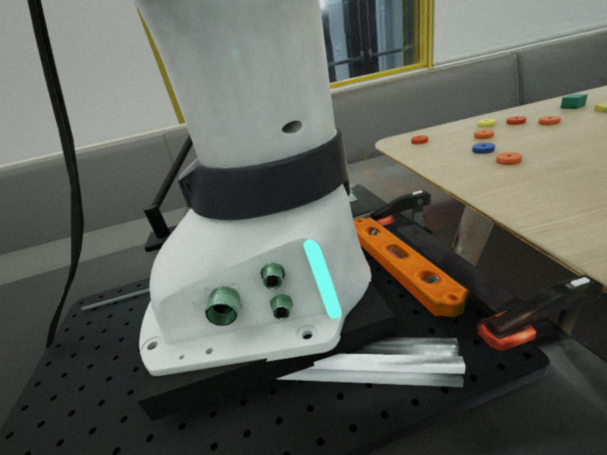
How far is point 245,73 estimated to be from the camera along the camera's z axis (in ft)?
0.56

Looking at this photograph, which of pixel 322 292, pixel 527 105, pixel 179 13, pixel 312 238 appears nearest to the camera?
pixel 179 13

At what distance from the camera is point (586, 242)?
0.31 metres

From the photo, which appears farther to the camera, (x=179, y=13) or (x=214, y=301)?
(x=214, y=301)

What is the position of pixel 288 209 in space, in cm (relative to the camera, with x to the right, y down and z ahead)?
(-1.0, -1.2, 21.1)

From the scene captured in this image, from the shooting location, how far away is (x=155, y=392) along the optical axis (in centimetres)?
22.4

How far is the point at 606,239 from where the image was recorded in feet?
1.01

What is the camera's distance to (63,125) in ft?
0.78

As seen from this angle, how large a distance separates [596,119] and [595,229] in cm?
44.5

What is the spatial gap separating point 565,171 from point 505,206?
0.473ft

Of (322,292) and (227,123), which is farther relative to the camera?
(322,292)

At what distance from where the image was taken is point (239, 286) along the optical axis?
22.7 cm

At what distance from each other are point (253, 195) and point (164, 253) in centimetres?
10.5

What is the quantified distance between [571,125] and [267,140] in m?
0.70

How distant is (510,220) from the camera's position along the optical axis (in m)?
0.37

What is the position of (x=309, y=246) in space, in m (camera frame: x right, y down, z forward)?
(0.004, 0.013, 0.210)

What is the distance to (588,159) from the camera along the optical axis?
464 millimetres
